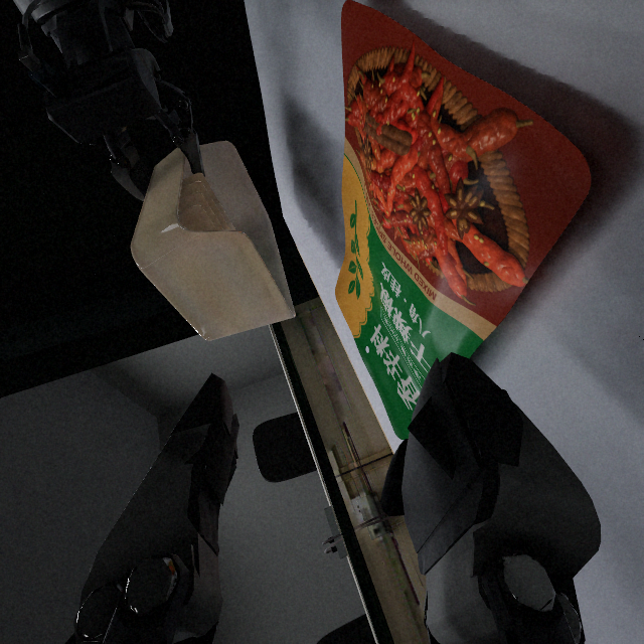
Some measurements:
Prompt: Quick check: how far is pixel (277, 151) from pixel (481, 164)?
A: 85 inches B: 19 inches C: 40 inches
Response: B: 19 inches

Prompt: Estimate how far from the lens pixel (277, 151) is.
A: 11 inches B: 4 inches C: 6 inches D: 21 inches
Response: D: 21 inches

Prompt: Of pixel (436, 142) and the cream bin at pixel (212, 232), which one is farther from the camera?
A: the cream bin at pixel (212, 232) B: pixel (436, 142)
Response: A: the cream bin at pixel (212, 232)

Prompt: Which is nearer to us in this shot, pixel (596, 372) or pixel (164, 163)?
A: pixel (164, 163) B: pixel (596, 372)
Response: B: pixel (596, 372)

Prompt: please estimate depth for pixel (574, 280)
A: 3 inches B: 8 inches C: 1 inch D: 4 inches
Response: D: 4 inches

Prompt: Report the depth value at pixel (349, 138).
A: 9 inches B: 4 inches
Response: A: 9 inches

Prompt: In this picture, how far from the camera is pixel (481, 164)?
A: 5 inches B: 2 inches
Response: A: 5 inches

